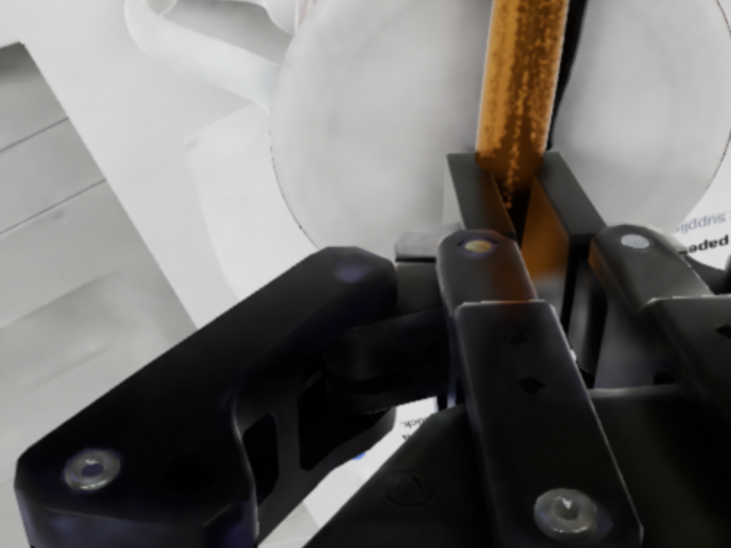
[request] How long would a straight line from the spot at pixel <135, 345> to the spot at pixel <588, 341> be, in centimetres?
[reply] 34.8 centimetres
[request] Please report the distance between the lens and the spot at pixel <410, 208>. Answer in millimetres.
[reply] 182 millimetres
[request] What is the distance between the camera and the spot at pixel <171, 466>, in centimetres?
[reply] 8.5 centimetres
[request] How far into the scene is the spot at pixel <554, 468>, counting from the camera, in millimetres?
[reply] 78 millimetres
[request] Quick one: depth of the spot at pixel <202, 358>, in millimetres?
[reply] 100 millimetres
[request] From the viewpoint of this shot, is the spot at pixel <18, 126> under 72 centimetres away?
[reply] yes
